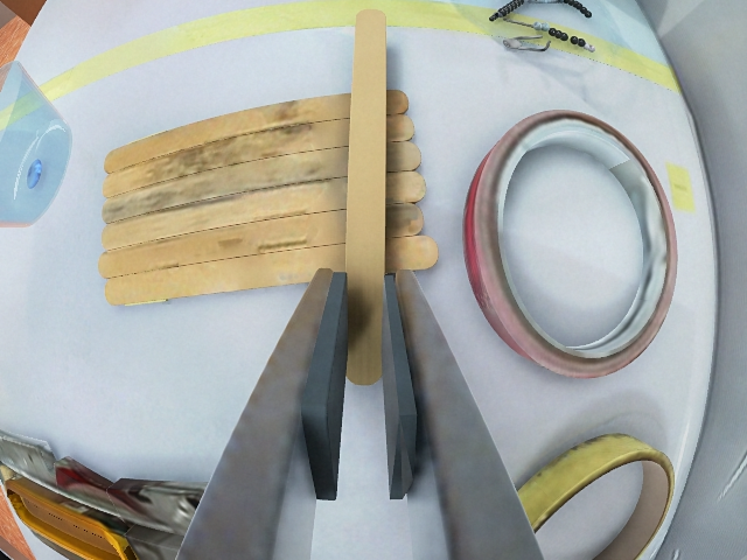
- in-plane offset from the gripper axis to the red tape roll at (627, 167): Right by 0.09 metres; up by 0.04 metres.
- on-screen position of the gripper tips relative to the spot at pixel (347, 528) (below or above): Above.
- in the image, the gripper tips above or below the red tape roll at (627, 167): Below.
